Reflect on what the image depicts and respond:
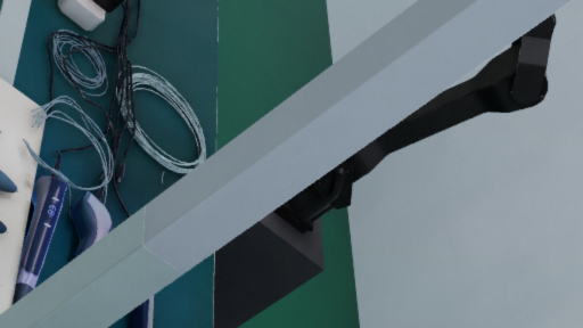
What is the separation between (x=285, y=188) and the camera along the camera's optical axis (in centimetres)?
82.3

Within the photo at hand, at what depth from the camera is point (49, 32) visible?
1500 mm

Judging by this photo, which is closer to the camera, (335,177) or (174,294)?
(174,294)

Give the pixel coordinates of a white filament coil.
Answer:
(147,80)

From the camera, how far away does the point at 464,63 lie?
0.761 meters

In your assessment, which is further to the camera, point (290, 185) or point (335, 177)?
point (335, 177)

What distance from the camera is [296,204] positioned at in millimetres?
1687

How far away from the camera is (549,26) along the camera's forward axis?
1512 millimetres

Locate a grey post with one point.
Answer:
(306, 122)

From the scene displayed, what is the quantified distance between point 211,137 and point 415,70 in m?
0.921

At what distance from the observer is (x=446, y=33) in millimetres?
746

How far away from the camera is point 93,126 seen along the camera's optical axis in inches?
57.48

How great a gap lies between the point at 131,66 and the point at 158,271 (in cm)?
73.6

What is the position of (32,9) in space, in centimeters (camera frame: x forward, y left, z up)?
(149.9, 31.2, 18.6)

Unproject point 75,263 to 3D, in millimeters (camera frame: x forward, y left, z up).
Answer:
(910, 158, -73)

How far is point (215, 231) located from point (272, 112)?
0.299 ft

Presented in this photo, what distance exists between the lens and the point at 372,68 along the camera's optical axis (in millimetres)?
771

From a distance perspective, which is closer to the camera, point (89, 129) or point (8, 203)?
point (8, 203)

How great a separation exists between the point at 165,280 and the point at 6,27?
0.648 metres
